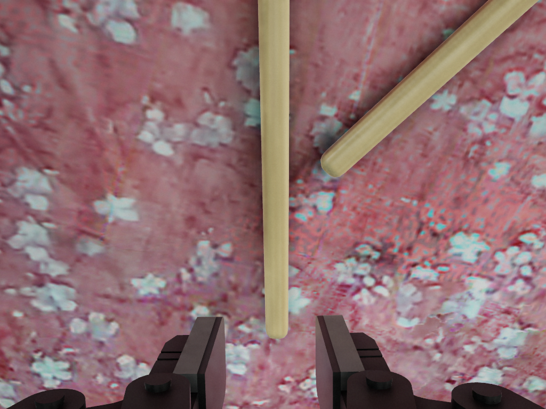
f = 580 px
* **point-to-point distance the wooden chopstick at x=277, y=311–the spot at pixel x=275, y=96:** 65 mm.
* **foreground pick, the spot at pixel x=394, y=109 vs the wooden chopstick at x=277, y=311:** The spot at pixel x=394, y=109.
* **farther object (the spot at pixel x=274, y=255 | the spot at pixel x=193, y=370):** The spot at pixel x=274, y=255.
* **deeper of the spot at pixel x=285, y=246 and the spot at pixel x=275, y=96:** The spot at pixel x=285, y=246.
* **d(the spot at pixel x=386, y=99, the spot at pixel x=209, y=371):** 75 mm.
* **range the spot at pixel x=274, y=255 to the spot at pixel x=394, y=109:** 50 mm.
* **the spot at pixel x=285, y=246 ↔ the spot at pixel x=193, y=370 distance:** 49 mm.
